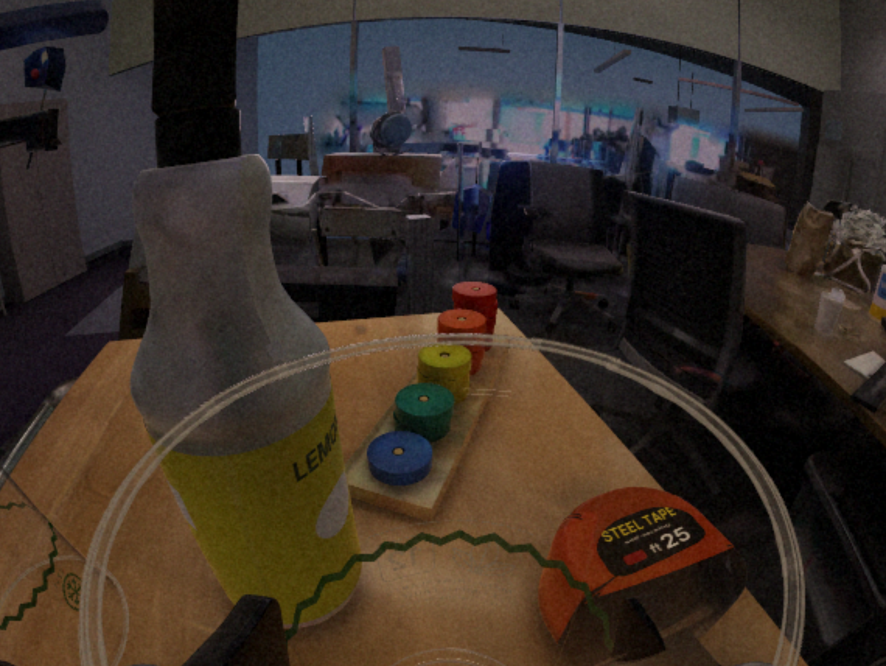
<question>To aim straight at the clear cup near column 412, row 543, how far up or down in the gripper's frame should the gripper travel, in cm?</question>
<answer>1.2 cm up.</answer>
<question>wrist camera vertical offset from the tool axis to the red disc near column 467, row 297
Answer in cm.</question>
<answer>10.2 cm up.</answer>
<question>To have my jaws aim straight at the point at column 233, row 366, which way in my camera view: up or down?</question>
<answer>Up.</answer>
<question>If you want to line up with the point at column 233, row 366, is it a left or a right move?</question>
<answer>Left.</answer>
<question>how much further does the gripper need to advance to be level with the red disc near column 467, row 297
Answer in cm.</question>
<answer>Around 26.5 cm.</answer>
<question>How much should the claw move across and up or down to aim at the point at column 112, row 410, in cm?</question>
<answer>27.3 cm left, 0.7 cm up.</answer>
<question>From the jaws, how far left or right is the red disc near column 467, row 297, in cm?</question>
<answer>1.6 cm right.</answer>
